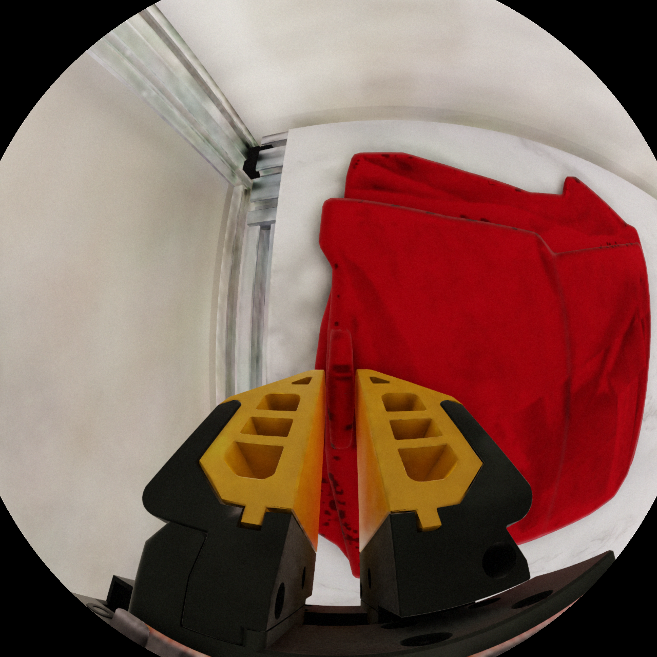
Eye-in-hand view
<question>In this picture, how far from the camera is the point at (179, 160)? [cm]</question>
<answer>13.0 cm</answer>
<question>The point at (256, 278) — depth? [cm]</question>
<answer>16.8 cm</answer>
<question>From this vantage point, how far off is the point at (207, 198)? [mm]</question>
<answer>170 mm</answer>
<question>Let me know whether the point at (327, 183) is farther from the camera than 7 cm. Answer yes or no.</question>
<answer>Yes</answer>
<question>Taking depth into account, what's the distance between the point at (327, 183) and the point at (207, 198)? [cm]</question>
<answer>10.5 cm</answer>
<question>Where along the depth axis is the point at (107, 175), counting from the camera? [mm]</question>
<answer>79 mm</answer>
